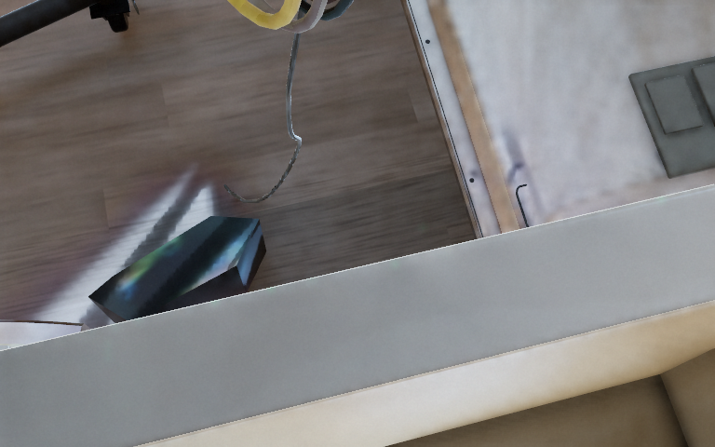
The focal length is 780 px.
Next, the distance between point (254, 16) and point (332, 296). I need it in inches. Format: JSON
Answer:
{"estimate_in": 10.2}
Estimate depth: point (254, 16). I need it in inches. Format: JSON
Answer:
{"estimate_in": 13.8}
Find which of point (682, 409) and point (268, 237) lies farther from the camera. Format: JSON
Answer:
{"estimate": "point (268, 237)"}
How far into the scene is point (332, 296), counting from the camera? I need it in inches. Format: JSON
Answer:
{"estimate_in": 4.6}
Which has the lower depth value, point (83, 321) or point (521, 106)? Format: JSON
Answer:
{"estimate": "point (521, 106)"}
